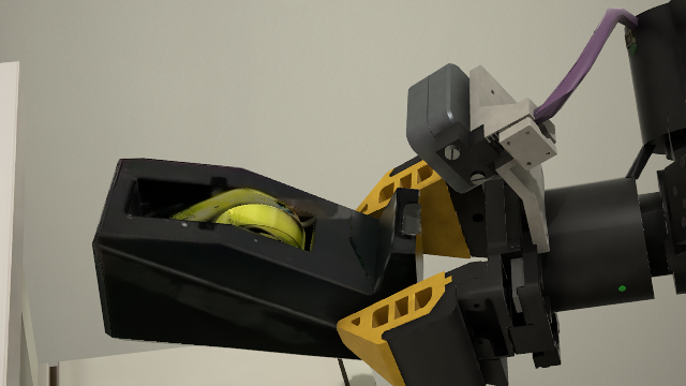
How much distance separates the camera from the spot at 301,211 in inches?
22.1

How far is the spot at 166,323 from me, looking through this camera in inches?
22.1

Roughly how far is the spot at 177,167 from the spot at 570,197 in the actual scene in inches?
7.2

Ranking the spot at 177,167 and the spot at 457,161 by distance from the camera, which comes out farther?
spot at 177,167

